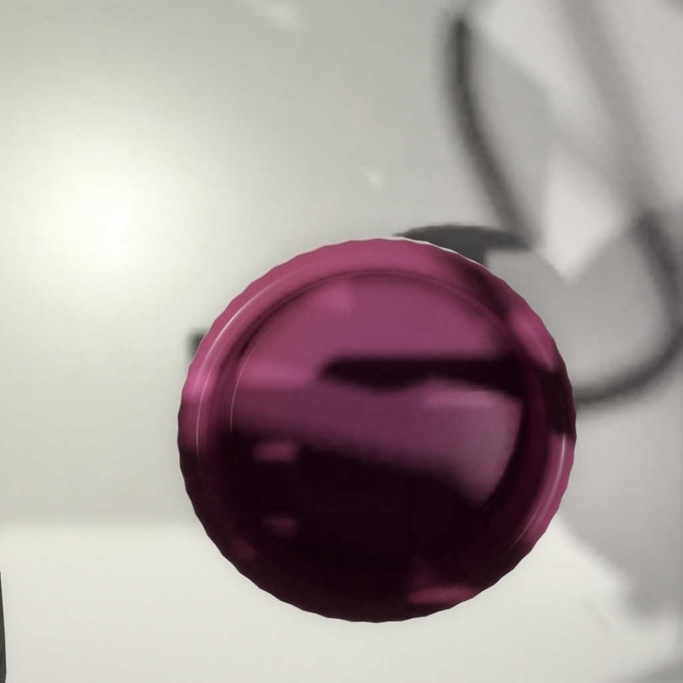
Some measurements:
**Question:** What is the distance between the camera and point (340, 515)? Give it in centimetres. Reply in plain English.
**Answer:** The range from the camera to point (340, 515) is 10.8 centimetres.

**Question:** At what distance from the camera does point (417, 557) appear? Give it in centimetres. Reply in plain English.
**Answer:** Point (417, 557) sits 10.9 centimetres from the camera.

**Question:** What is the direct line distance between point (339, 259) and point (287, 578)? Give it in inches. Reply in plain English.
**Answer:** The direct distance between point (339, 259) and point (287, 578) works out to 1.7 inches.

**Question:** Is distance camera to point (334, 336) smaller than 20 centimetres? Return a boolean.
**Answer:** True

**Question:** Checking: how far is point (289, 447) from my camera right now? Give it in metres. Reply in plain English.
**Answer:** The z-distance from the camera to point (289, 447) is 0.106 metres.

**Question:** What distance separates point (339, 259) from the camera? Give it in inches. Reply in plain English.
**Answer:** From the lens, point (339, 259) is about 3.7 inches away.

